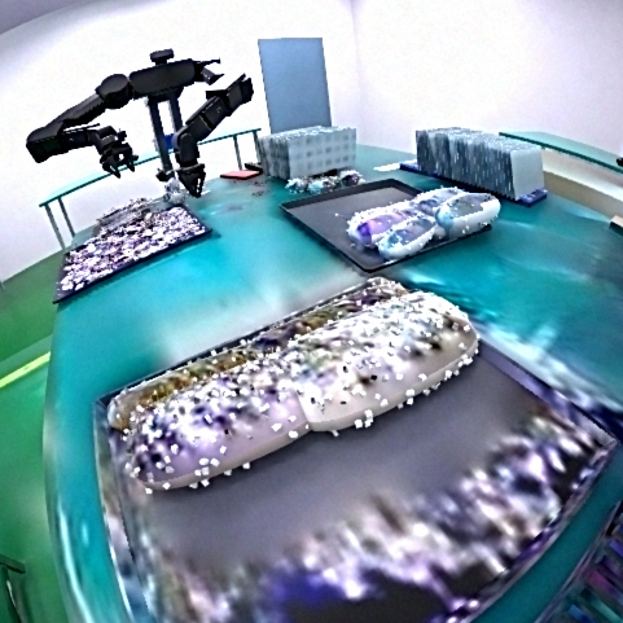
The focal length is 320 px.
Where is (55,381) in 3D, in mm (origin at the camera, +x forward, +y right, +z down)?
(371, -385, 107)

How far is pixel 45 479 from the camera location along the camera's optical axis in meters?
0.25

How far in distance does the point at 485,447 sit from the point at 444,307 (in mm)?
164

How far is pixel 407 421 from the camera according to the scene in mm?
286

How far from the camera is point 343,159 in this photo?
975mm

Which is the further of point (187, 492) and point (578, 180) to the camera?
point (578, 180)

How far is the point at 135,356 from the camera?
40.1 centimetres

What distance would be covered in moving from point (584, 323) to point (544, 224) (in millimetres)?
365

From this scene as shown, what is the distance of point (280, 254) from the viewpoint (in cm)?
58.0

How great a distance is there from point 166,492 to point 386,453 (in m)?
0.20

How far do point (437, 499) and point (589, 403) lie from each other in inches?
8.53

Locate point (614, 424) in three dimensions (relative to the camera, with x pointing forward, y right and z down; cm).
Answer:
(22.7, 33.1, 12.5)

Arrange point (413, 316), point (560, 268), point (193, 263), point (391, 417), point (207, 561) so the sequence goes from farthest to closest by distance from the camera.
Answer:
point (193, 263) → point (560, 268) → point (413, 316) → point (391, 417) → point (207, 561)

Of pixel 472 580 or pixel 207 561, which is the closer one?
pixel 472 580

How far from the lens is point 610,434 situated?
0.676 ft

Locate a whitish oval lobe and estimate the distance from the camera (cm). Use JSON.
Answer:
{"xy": [456, 210], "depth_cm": 50.1}

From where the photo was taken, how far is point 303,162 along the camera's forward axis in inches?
35.41

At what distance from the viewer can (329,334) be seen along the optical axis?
33.8cm

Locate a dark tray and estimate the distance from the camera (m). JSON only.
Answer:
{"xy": [58, 290], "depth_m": 0.575}
